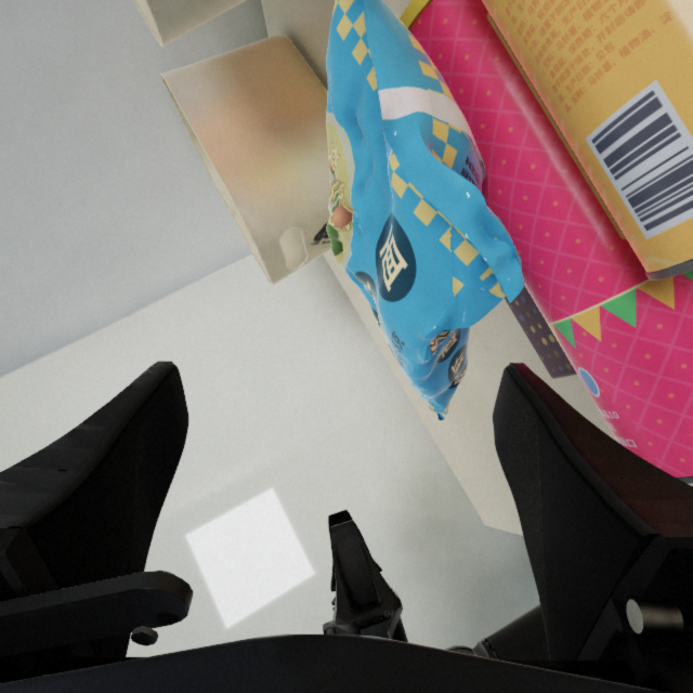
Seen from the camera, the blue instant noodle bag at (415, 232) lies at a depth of 165mm.
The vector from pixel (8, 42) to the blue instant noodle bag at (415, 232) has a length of 547mm.
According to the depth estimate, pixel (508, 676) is 56mm from the camera.
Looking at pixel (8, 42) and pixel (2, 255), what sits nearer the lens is pixel (8, 42).
